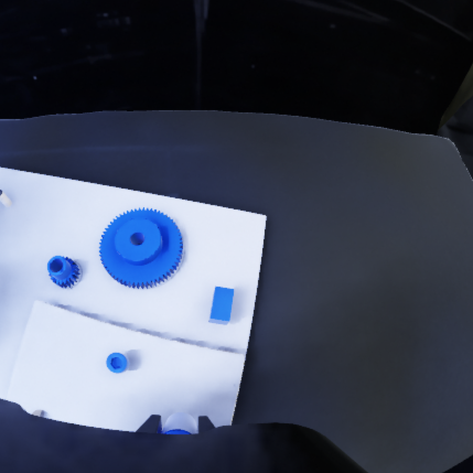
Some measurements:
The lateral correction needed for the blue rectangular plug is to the right.
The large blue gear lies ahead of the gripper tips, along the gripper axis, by ninety-two millimetres.
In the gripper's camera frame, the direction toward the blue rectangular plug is up.
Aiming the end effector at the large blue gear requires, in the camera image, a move up.
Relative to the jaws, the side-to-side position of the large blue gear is twenty-seven millimetres to the left.
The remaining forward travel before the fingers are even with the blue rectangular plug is sixty-eight millimetres.
